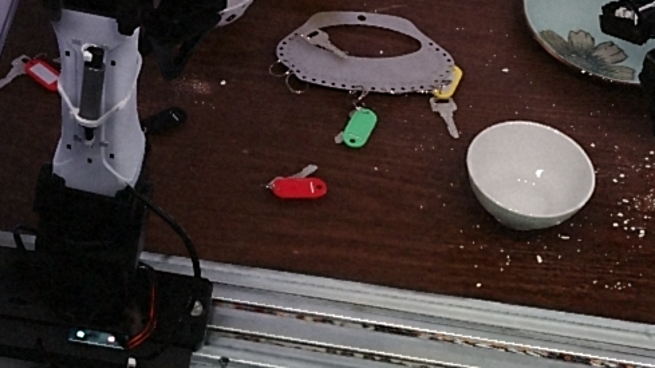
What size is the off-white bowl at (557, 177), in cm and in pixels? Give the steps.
Real size ≈ 11.1 cm
Edges: (469, 175), (594, 175)
Size in pixels = 594 - 469 = 125 px
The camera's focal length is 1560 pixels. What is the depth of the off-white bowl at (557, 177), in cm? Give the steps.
Distance = focal length · real size / size in pixels = 1560 · 11.1 / 125 = 138.5 cm
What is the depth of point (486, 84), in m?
1.51
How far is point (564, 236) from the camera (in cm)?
138.0
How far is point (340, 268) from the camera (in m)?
1.34
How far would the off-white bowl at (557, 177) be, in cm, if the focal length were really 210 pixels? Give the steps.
Distance = focal length · real size / size in pixels = 210 · 11.1 / 125 = 18.6 cm
